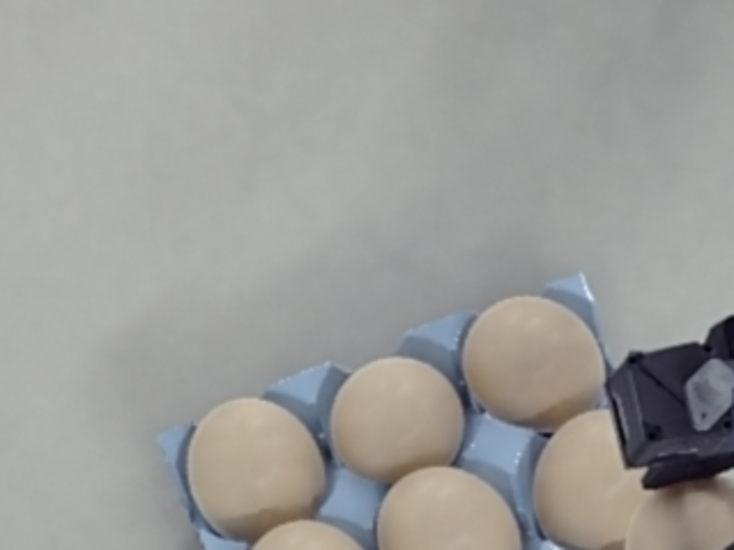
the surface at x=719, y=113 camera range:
6.1 feet
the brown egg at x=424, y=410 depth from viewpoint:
5.8 feet
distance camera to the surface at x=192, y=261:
6.1 feet
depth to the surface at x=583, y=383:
5.9 feet
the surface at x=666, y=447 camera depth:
4.9 feet
